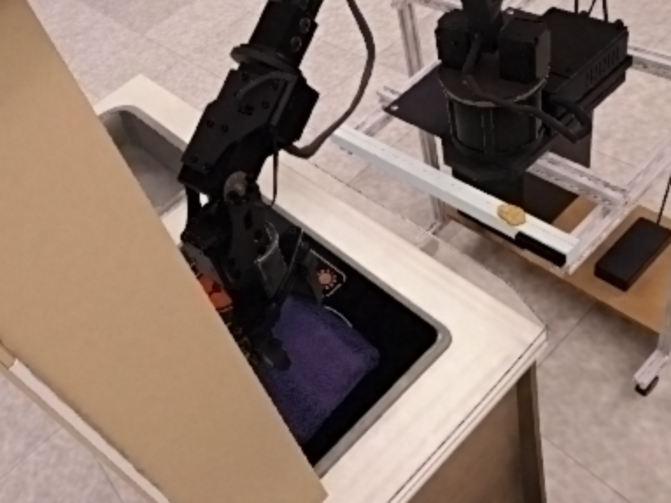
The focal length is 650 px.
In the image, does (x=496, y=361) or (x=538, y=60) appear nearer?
(x=496, y=361)

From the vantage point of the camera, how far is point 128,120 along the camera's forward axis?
2.763 feet

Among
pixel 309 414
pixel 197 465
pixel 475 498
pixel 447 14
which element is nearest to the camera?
pixel 197 465

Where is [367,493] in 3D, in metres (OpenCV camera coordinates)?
(0.019, 0.165, 0.479)

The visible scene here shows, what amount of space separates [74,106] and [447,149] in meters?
0.543

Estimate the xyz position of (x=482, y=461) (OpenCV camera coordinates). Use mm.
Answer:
(128, 186, 634)

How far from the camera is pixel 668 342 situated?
3.611 feet

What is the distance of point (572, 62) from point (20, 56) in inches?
23.30

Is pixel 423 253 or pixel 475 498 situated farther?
pixel 475 498

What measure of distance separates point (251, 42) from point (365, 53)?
5.390 ft

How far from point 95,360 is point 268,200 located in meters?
0.413

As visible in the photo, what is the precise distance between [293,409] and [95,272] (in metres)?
0.292

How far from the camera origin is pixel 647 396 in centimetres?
118.0

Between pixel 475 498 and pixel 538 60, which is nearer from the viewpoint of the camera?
pixel 538 60

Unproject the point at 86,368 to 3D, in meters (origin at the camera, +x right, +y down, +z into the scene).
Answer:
(-0.104, 0.049, 0.268)

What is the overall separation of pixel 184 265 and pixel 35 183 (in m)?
0.079

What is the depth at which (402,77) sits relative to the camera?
183.4 cm

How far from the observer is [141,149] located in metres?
0.876

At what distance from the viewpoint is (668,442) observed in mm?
1132

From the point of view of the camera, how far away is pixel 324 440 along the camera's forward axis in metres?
0.502

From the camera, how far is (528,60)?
1.906ft

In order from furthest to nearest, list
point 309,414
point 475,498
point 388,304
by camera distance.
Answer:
point 475,498
point 388,304
point 309,414

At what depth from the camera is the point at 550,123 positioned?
22.91 inches
